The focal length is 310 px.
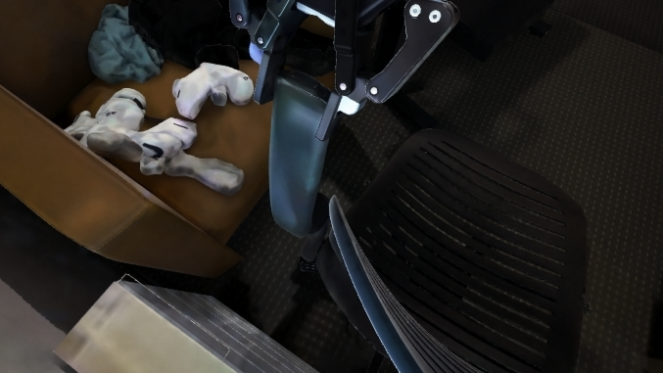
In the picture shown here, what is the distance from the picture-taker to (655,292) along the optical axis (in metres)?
1.080

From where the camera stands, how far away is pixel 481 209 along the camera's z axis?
27.17 inches

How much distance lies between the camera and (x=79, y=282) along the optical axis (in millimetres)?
743

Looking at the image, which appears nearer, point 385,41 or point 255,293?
point 255,293

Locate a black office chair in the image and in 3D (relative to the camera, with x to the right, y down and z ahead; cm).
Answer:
(420,319), at (17.0, 25.5, 61.0)

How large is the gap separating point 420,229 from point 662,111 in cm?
147.8

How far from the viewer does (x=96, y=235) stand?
1.328 ft

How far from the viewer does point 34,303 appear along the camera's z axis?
1.748 feet

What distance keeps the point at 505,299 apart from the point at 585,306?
0.134m

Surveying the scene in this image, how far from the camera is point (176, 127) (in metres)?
0.679

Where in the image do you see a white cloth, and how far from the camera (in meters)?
[162, 136], 0.646 meters

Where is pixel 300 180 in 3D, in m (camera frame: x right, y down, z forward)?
(-0.028, -0.005, 0.280)

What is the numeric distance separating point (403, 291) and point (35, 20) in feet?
3.093

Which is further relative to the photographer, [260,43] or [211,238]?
[211,238]

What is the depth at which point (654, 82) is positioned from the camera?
1440 mm

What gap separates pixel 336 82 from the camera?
0.186 meters

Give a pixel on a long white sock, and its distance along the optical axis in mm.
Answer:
(231,182), 670 mm

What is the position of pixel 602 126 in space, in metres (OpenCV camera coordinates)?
(1.137, -0.252, 1.331)

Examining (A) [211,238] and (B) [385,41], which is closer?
(A) [211,238]

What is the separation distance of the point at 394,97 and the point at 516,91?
56.2cm
